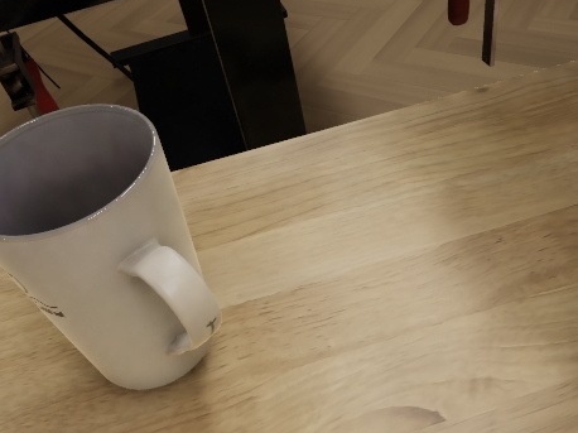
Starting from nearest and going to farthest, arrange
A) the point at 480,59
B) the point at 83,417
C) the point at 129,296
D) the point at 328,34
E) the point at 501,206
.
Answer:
the point at 129,296 < the point at 83,417 < the point at 501,206 < the point at 480,59 < the point at 328,34

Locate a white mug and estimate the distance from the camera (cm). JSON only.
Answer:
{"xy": [90, 236], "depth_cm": 22.5}

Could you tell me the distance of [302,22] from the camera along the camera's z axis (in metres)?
2.00

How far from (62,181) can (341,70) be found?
154.3cm

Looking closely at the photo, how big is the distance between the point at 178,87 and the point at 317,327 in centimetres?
81.3

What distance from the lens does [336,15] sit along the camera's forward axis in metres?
2.00

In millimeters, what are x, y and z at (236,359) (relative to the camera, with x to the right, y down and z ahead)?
(-28, 76, 318)

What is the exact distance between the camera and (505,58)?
5.464 feet

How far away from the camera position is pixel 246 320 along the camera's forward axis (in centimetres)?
33.5

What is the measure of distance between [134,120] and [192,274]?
3.25 inches

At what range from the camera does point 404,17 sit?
1.92 meters

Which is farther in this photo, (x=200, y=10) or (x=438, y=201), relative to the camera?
(x=200, y=10)

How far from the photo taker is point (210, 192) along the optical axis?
41.7 cm

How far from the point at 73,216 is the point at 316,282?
0.448ft

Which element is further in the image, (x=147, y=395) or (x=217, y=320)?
(x=147, y=395)

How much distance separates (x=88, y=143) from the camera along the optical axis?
0.29 m

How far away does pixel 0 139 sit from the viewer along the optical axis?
268 millimetres

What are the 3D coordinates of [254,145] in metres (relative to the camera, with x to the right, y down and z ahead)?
(-0.044, -0.089, 0.755)
